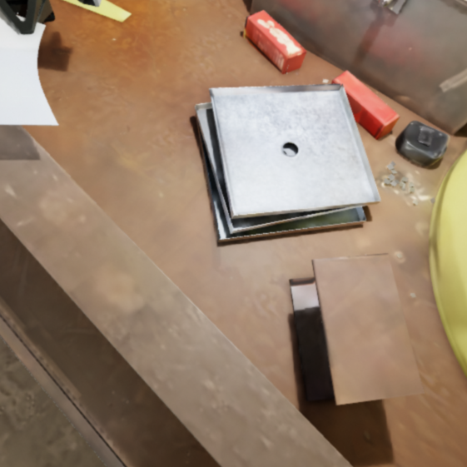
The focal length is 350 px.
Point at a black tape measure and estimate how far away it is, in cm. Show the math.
Pixel: (430, 151)
Edges: (399, 134), (444, 154)
Apparent size = sqrt((444 - 399)**2 + (154 - 134)**2) = 49 px
Real size ~ 8.1 cm
Depth = focal length * real size / apparent size = 350 * 8.1 / 49 = 57.9 cm
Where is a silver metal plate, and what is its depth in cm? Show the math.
Pixel: (254, 184)
Edges: (220, 153), (361, 139)
Apparent size = sqrt((361 - 220)**2 + (153 - 139)**2) = 142 px
Real size ~ 23.5 cm
Depth = focal length * real size / apparent size = 350 * 23.5 / 142 = 57.9 cm
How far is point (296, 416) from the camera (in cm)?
36.5
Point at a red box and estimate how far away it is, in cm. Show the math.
Pixel: (290, 60)
Edges: (246, 17), (300, 67)
Apparent size = sqrt((300 - 246)**2 + (67 - 17)**2) = 74 px
Real size ~ 13.1 cm
Depth = focal length * real size / apparent size = 350 * 13.1 / 74 = 62.0 cm
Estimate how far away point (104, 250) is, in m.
0.406
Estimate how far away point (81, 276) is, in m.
0.393
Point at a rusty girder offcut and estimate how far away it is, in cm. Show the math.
Pixel: (347, 350)
Edges: (344, 256), (365, 401)
Apparent size = sqrt((365 - 344)**2 + (401 - 256)**2) = 147 px
Real size ~ 16.4 cm
Depth = focal length * real size / apparent size = 350 * 16.4 / 147 = 39.0 cm
